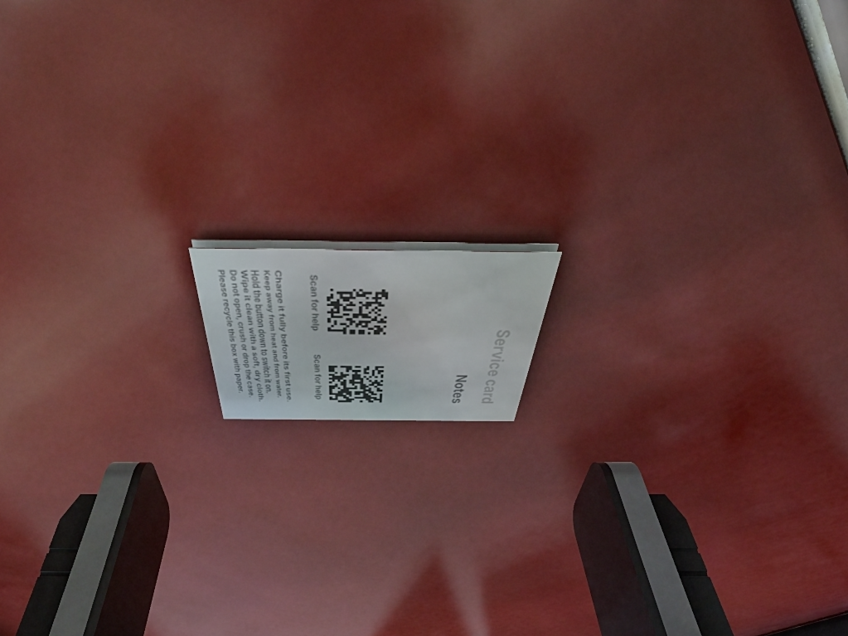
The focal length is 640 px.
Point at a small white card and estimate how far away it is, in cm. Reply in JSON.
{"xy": [440, 366], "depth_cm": 14.2}
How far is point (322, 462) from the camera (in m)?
0.175
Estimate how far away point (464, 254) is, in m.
0.121
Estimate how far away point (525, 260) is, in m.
0.122
